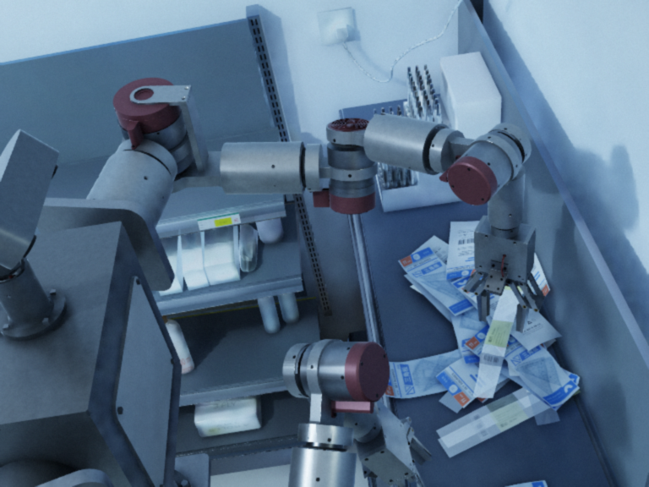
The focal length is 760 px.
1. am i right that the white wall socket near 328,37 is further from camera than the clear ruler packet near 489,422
Yes
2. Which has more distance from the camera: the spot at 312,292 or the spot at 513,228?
The spot at 312,292
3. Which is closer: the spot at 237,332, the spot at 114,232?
The spot at 114,232
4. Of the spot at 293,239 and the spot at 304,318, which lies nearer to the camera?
The spot at 293,239
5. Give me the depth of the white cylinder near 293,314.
2.26 metres
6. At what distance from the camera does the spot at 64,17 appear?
1.78 metres
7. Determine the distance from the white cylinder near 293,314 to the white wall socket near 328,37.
0.83 metres
